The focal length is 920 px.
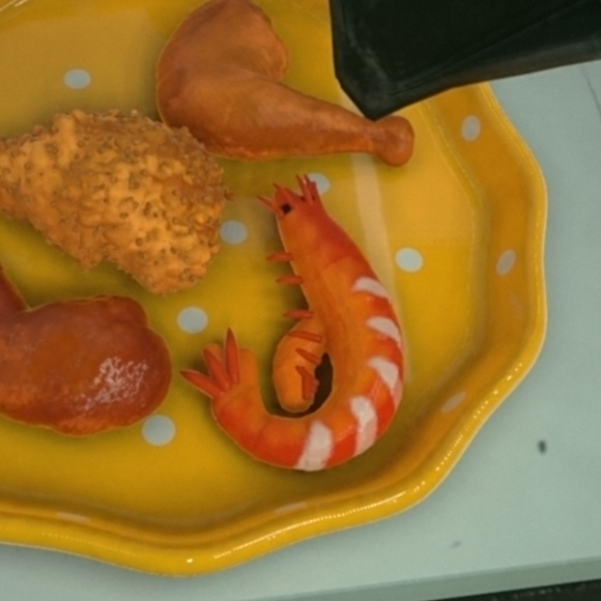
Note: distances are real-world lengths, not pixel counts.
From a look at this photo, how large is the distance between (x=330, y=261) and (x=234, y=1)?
0.093m

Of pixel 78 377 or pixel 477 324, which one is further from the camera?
pixel 477 324

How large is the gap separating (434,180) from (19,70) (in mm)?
121

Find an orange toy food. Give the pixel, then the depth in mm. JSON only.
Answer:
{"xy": [203, 55], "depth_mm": 246}

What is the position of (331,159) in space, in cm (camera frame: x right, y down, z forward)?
(0.9, -4.0, 25.7)

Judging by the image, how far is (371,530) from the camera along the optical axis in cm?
21.5

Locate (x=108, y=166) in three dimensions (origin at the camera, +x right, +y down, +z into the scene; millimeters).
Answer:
(-45, -31, 213)

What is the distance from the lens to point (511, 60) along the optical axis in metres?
0.142

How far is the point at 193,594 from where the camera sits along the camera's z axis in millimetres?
202

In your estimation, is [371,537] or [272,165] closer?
[371,537]

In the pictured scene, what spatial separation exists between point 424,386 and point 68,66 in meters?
0.135

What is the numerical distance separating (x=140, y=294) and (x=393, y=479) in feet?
0.253

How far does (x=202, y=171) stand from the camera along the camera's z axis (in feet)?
0.741

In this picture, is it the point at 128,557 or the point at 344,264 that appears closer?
the point at 128,557

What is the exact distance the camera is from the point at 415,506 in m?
0.219

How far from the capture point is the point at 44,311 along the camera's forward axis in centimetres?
20.4

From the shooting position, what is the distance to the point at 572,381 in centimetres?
24.3

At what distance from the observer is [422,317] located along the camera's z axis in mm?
235
